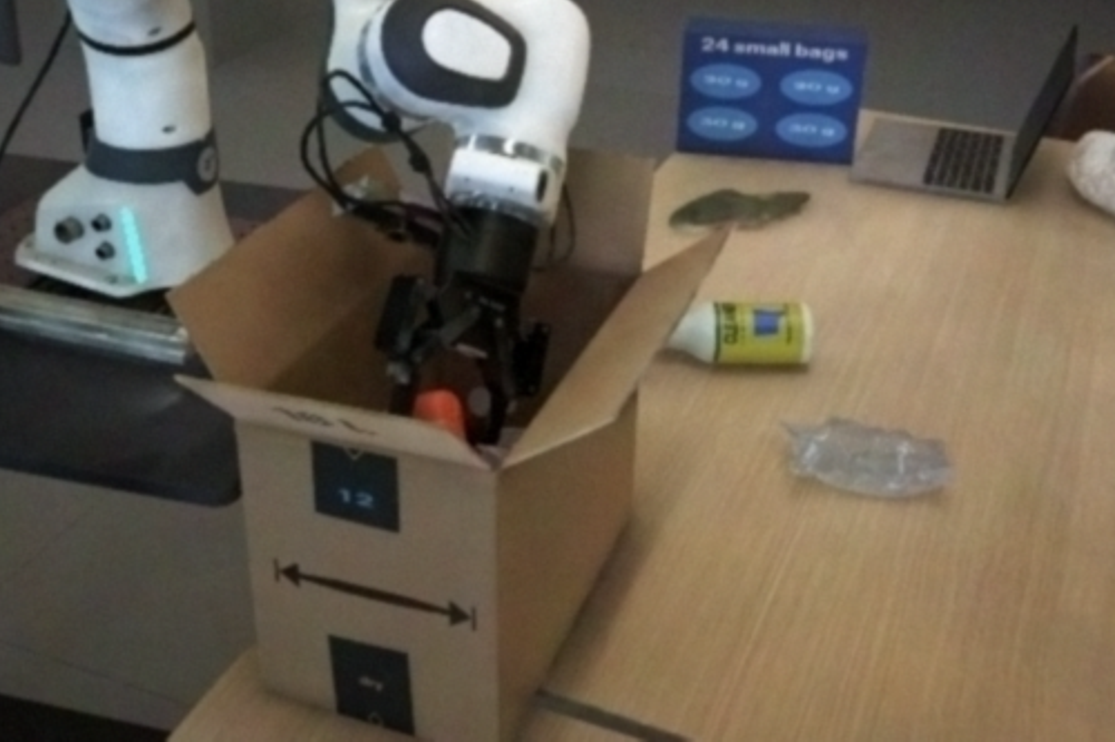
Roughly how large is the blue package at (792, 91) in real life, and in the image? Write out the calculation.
True span ≈ 27.5 cm
Opposite edges: (680, 84), (860, 96)
Span in the image = sqrt((860 - 680)^2 + (96 - 84)^2) = 180 px
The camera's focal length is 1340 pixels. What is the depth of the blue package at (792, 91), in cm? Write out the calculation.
Depth = focal length * true span / span in the image = 1340 * 27.5 / 180 = 204.7 cm
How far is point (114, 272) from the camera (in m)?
1.330
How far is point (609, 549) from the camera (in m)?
1.247
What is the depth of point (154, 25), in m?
1.204
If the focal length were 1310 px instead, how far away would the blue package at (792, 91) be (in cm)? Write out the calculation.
Depth = focal length * true span / span in the image = 1310 * 27.5 / 180 = 200.1 cm
